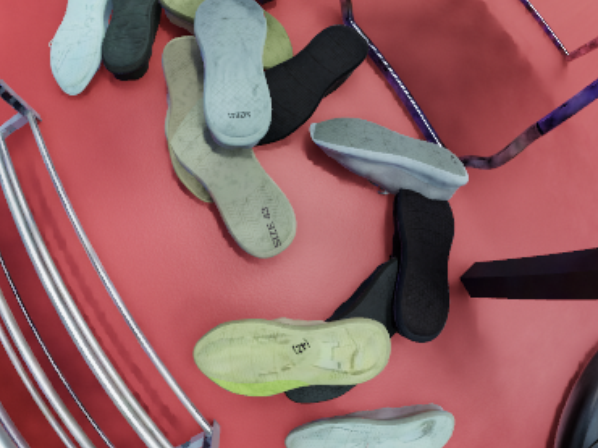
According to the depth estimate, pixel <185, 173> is 471 millimetres from the camera.
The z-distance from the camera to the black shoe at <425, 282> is 469 millimetres.
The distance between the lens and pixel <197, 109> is 476 millimetres.
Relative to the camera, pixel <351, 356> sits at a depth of 426 millimetres.
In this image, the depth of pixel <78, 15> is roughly 456 millimetres.
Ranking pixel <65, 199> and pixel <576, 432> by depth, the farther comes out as pixel <576, 432>.
